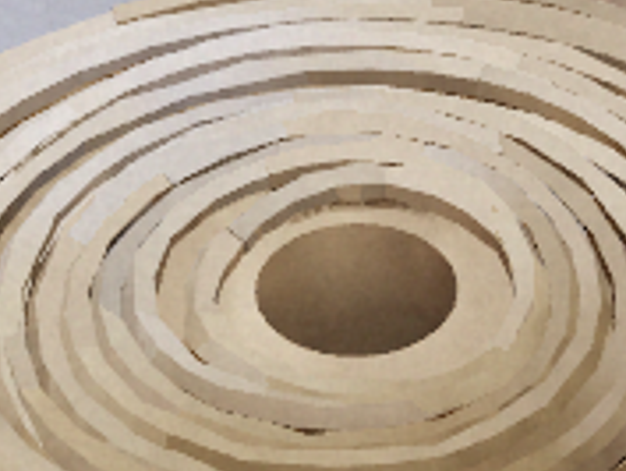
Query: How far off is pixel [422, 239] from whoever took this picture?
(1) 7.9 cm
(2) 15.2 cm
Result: 1
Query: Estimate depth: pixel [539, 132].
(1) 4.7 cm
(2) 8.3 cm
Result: 2
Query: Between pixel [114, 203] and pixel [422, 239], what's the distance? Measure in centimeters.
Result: 1.6 cm
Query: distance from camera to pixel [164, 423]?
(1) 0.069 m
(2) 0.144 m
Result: 1
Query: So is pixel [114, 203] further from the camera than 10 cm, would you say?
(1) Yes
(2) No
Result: 2
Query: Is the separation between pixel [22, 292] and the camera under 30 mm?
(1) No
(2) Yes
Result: 1
